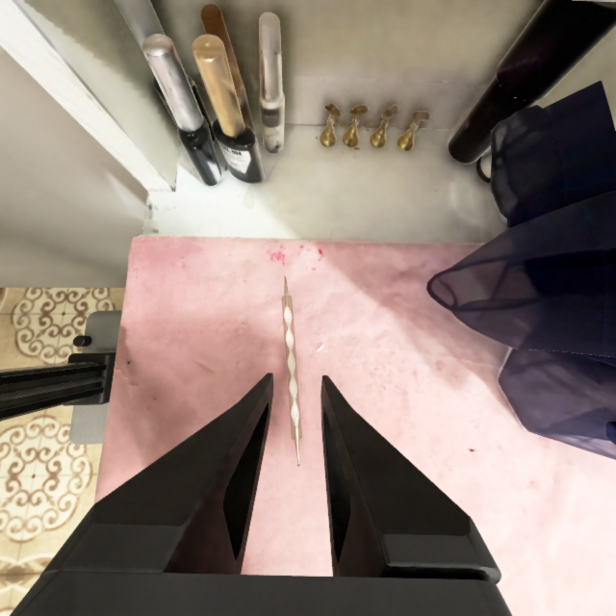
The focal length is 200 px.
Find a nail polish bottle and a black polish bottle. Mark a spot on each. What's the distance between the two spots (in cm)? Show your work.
Nail polish bottle: at (201, 148), depth ≈ 14.0 cm
Black polish bottle: at (242, 165), depth ≈ 15.2 cm
Difference in the image plane ≈ 2.4 cm
Depth difference = 15.2 - 14.0 = 1.2 cm
Straight-line distance = √(difference in the image plane² + depth difference²) = √(2.4² + 1.2²) = 2.7 cm
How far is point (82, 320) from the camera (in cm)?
93.9
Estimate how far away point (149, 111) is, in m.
0.142
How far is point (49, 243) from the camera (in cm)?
52.7
